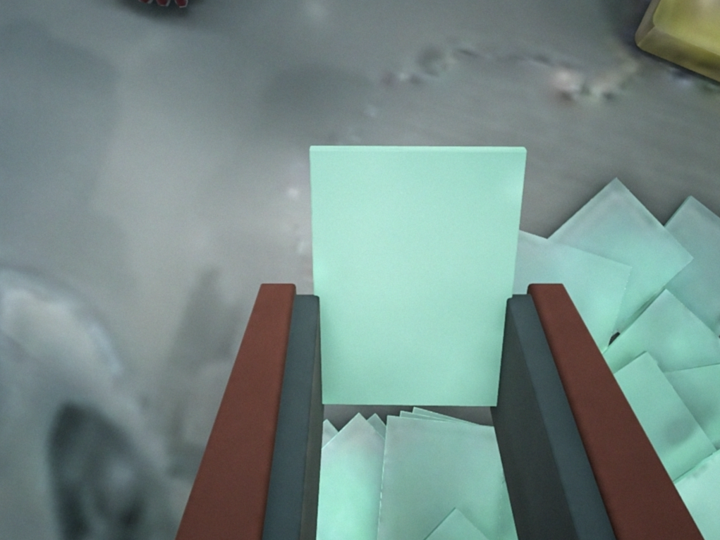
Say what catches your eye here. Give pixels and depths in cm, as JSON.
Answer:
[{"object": "green spacer", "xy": [412, 330], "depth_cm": 8.8}]

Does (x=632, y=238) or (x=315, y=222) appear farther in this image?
(x=632, y=238)

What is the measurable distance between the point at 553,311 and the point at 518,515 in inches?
0.91

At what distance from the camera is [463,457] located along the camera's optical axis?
0.15 meters

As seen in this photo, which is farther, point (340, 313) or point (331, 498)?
point (331, 498)

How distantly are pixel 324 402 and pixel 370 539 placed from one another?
72mm

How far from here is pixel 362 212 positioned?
0.08m

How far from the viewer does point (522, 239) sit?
157mm

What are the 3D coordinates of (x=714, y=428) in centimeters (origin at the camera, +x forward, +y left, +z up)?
(14.8, -7.3, -3.3)

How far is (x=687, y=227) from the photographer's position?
160 mm

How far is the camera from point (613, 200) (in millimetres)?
158

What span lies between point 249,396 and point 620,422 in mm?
35

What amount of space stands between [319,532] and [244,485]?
0.10 m

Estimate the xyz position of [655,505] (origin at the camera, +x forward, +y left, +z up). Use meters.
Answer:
(0.059, -0.025, -0.020)

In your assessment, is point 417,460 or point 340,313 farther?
point 417,460

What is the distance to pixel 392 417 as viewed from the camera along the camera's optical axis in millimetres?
151

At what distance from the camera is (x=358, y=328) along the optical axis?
3.46 inches

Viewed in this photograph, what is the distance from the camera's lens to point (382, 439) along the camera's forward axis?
154 millimetres
